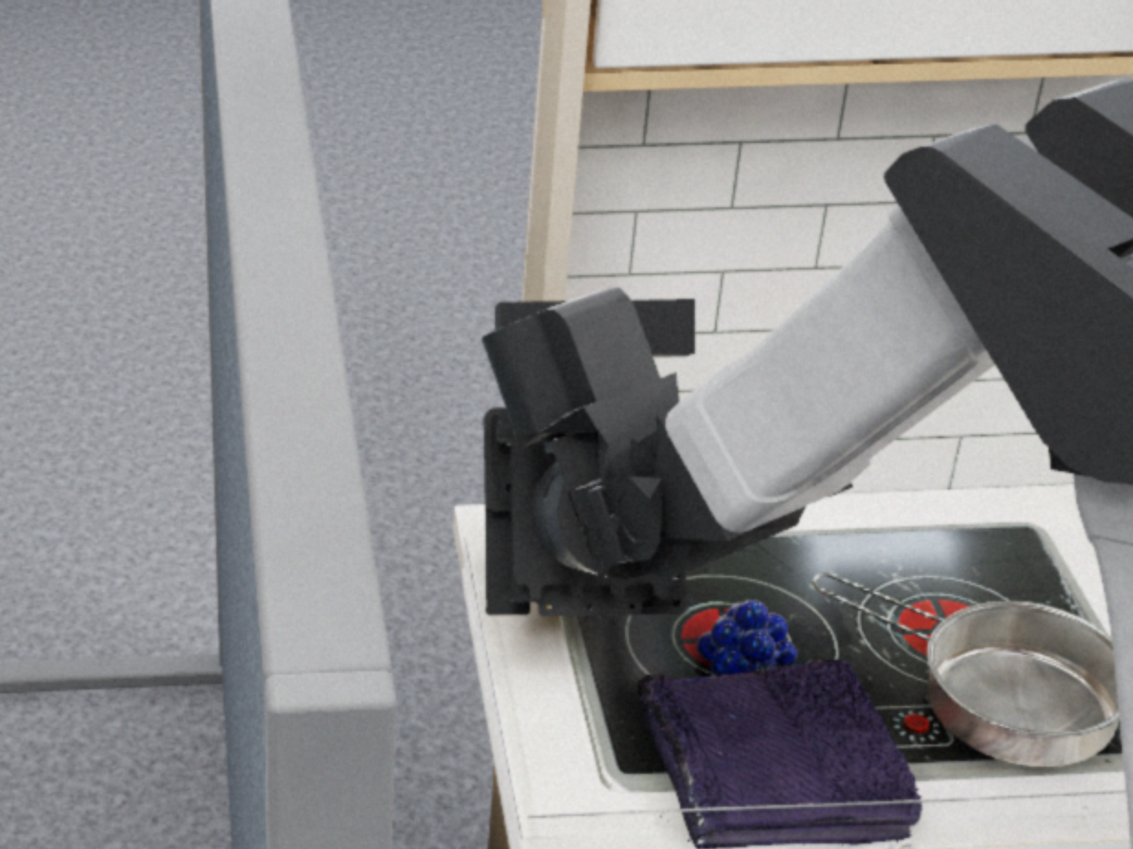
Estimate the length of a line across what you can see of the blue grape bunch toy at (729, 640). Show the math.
Actual span ≈ 4.7 cm
Edge pixels: (696, 649), (788, 626)
Span in the image = sqrt((788 - 696)^2 + (649 - 626)^2) = 95 px
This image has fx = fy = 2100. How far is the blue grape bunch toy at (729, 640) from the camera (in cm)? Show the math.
Depth = focal length * actual span / span in the image = 2100 * 4.7 / 95 = 103.9 cm
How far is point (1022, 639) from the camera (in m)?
1.07
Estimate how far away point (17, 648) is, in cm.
208.2
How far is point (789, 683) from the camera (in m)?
1.03
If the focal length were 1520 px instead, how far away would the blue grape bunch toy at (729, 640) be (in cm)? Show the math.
Depth = focal length * actual span / span in the image = 1520 * 4.7 / 95 = 75.2 cm
